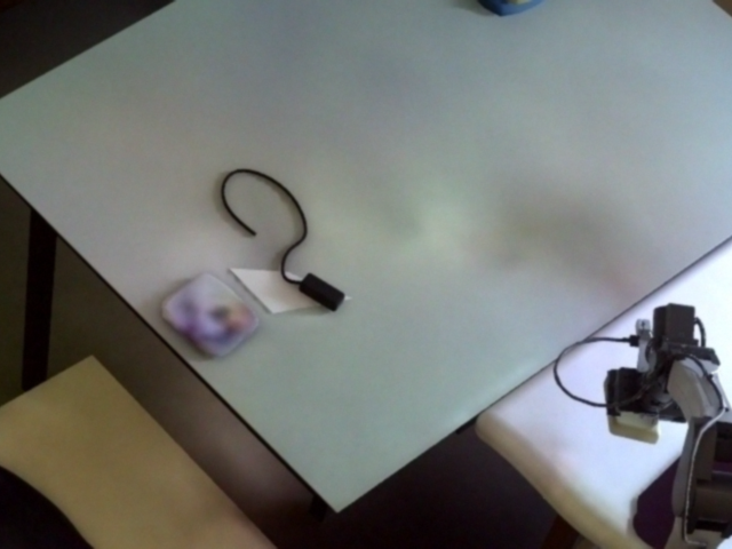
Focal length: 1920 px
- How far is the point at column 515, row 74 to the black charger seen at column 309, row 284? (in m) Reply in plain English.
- It comes to 0.61 m.
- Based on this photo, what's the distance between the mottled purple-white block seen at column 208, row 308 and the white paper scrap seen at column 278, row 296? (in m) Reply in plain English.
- Around 0.12 m.
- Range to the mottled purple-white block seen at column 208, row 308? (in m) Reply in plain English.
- It's roughly 2.92 m from the lens.
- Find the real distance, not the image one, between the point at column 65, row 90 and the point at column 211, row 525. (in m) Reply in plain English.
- Best guess: 0.77 m.
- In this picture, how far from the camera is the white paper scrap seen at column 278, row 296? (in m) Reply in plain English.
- Around 2.97 m.
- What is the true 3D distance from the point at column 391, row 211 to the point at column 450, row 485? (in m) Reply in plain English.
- roughly 0.89 m
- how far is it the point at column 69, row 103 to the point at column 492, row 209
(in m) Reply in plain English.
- My estimate is 0.71 m.
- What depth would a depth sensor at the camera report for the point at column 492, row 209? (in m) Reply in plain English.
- 3.14 m or so.
